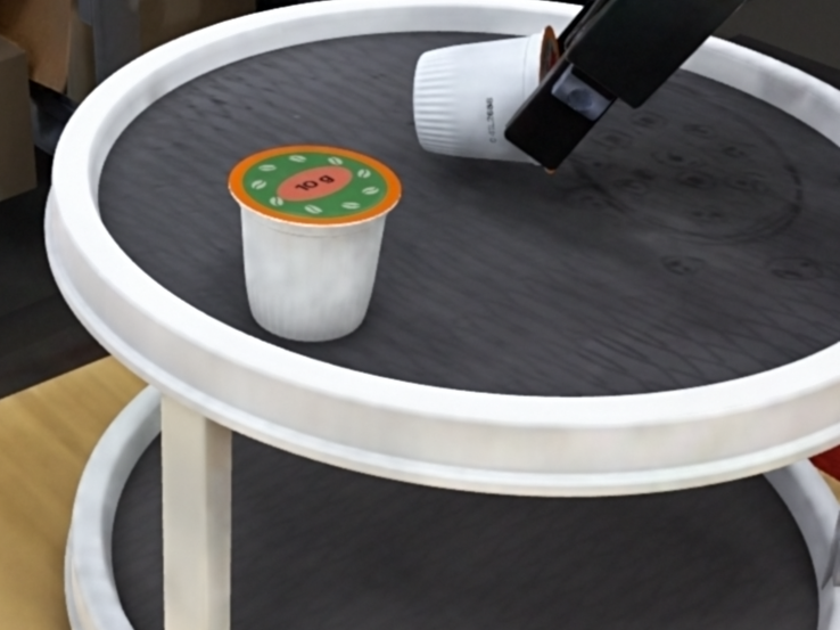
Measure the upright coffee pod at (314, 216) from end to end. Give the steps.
Real size ≈ 5.9 cm
Endpoints: (314, 146), (314, 341)
Size in pixels = 341 - 146 = 195 px
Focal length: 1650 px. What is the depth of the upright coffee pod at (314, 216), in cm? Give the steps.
Distance = focal length × real size / size in pixels = 1650 × 5.9 / 195 = 49.9 cm
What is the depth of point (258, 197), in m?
0.47
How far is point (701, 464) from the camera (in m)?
0.45
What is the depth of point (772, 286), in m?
0.52
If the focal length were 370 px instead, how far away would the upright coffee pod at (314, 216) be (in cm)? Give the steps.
Distance = focal length × real size / size in pixels = 370 × 5.9 / 195 = 11.2 cm
